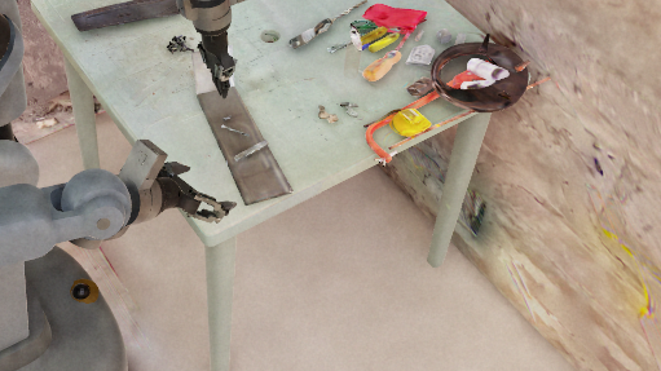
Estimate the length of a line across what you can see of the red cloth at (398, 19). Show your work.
Physical size ≈ 12.4 cm
Opposite edges: (363, 14), (418, 23)
Size in the image = √((418 - 363)² + (23 - 14)²) = 56 px
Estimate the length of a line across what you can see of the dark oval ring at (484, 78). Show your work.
Physical size ≈ 19.4 cm
Opposite edges: (443, 51), (517, 100)
Size in the image = √((517 - 443)² + (100 - 51)²) = 89 px
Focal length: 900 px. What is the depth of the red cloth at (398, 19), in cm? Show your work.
Depth = focal length × physical size / size in the image = 900 × 12.4 / 56 = 199.3 cm
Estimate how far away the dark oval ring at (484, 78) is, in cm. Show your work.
Depth = focal length × physical size / size in the image = 900 × 19.4 / 89 = 196.2 cm
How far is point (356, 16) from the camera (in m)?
2.04
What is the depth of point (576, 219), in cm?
202.4
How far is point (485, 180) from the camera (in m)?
2.26
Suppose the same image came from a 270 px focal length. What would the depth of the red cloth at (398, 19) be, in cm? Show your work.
Depth = focal length × physical size / size in the image = 270 × 12.4 / 56 = 59.8 cm
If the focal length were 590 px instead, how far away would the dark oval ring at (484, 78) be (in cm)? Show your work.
Depth = focal length × physical size / size in the image = 590 × 19.4 / 89 = 128.6 cm
